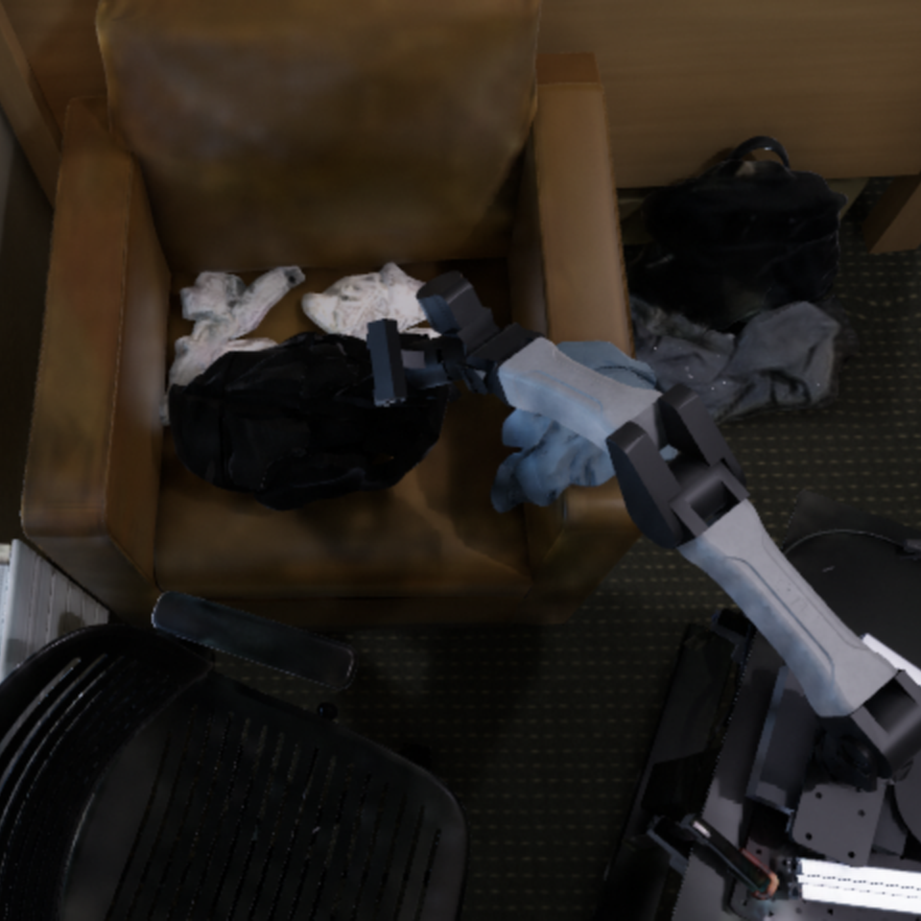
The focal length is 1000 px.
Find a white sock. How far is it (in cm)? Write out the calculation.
Location: (373, 300)
Edge pixels: (308, 316), (387, 288)
Span in the image = sqrt((387 - 308)^2 + (316 - 288)^2) = 84 px
Actual span: about 12.9 cm
Depth = focal length * actual span / span in the image = 1000 * 12.9 / 84 = 153.6 cm
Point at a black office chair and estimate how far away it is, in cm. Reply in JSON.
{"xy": [81, 764], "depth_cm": 112.8}
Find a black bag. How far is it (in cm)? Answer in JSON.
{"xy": [756, 261], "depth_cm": 185.2}
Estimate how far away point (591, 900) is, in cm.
166.7
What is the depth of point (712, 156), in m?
1.80
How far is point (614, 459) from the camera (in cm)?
90.9
